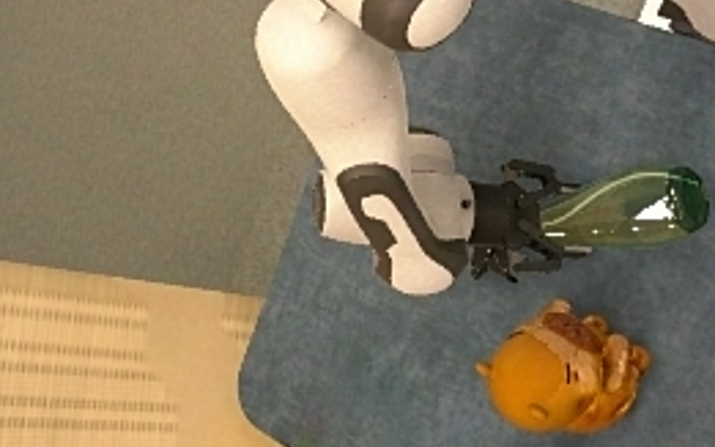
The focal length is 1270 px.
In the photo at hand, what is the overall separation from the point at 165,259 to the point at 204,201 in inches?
7.08

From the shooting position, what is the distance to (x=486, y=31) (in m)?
1.715

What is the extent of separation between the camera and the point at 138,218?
3.153 metres

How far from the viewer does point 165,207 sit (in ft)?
10.166

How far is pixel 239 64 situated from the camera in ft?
9.878

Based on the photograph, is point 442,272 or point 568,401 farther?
point 568,401

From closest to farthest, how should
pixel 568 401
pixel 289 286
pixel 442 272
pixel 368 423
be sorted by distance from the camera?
pixel 442 272 → pixel 568 401 → pixel 368 423 → pixel 289 286

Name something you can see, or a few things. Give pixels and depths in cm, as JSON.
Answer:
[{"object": "green spray bottle", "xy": [625, 209], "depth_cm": 144.7}]

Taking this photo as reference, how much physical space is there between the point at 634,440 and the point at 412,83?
22.13 inches

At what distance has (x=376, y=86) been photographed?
1115 millimetres

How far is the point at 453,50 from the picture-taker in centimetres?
174.3

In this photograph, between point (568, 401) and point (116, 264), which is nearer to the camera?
point (568, 401)

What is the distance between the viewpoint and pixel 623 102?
5.200 feet

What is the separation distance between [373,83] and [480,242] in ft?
1.411

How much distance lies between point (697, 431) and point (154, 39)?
2062 millimetres

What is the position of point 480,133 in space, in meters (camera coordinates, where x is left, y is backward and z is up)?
(-0.162, -1.701, 0.121)

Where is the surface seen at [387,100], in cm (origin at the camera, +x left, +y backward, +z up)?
(-2.7, -114.2, 11.1)

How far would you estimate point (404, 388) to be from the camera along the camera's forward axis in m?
1.722
